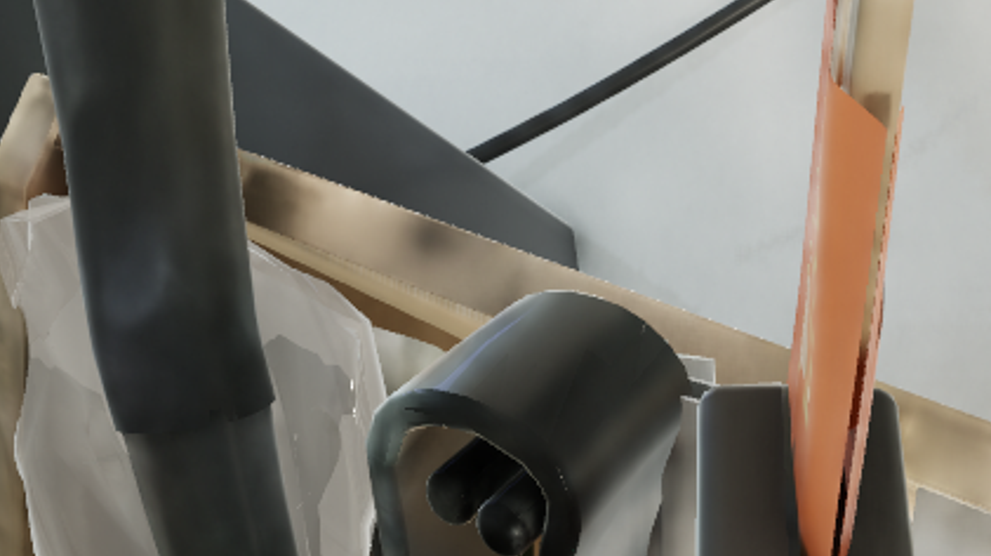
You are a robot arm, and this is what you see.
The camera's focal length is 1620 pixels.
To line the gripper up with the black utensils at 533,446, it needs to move 23 mm left.
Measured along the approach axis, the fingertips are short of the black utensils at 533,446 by 16 mm.
